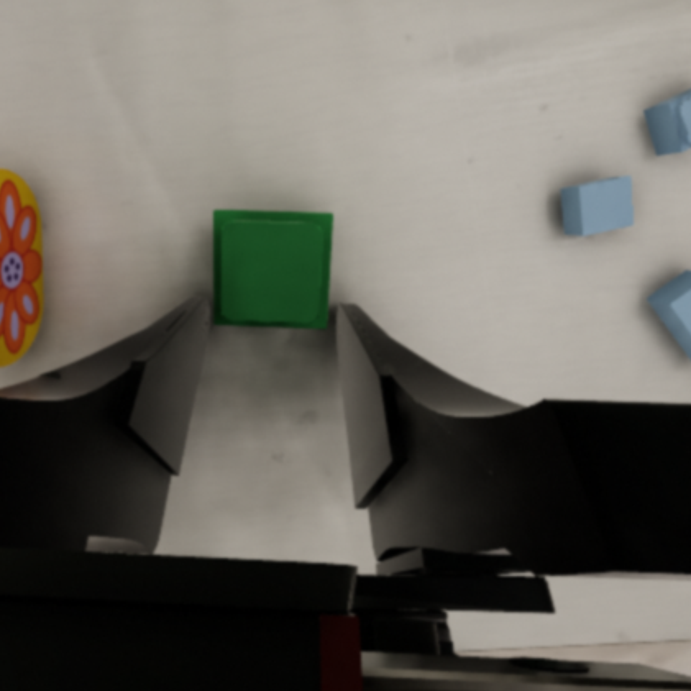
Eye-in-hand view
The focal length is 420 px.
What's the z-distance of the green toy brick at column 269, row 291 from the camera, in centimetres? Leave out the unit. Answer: 10.8
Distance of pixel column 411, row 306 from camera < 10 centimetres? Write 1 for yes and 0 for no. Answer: 0
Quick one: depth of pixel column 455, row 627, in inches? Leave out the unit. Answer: 8.2
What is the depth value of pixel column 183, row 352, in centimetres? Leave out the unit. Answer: 11.3
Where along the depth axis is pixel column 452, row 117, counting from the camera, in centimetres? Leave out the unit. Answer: 14.0
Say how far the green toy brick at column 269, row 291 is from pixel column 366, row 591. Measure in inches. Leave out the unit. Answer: 2.7
